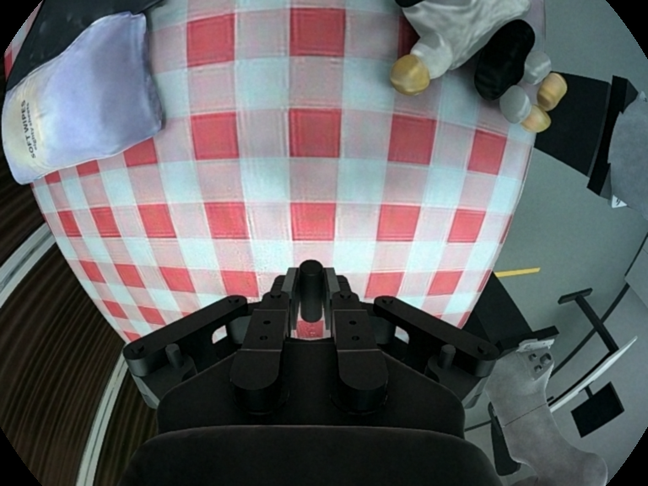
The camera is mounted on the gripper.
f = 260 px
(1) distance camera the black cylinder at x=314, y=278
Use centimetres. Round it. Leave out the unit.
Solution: 14
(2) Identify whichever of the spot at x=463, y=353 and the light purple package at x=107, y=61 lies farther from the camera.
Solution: light purple package at x=107, y=61
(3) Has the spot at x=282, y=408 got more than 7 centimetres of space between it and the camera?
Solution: no
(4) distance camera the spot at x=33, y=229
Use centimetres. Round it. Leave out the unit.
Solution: 30
